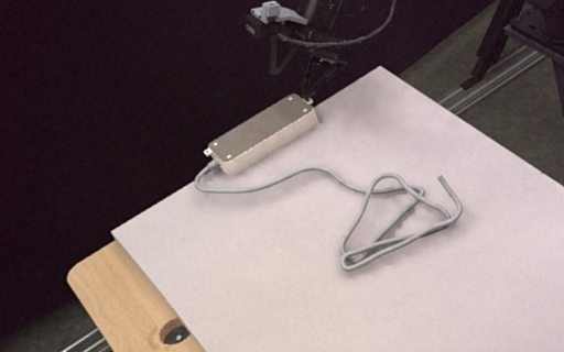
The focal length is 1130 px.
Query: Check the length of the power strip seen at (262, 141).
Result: 0.6 ft
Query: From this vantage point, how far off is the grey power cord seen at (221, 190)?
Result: 5.4 ft
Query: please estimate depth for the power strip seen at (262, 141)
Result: 5.6 ft
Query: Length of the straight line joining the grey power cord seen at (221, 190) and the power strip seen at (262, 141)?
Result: 0.4 ft
